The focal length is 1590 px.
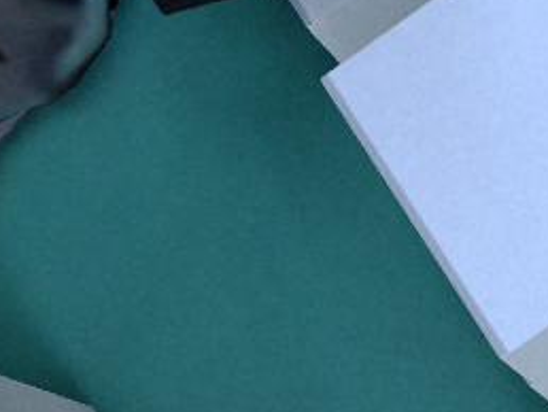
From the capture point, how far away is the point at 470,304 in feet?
0.981

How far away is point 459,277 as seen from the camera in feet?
0.988

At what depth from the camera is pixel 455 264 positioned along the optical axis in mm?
302

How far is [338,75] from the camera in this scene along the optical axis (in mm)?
323

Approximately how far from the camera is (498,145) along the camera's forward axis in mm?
306

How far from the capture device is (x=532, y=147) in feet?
0.994

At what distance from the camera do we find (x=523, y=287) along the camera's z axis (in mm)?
296

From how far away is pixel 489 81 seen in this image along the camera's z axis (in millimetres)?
310
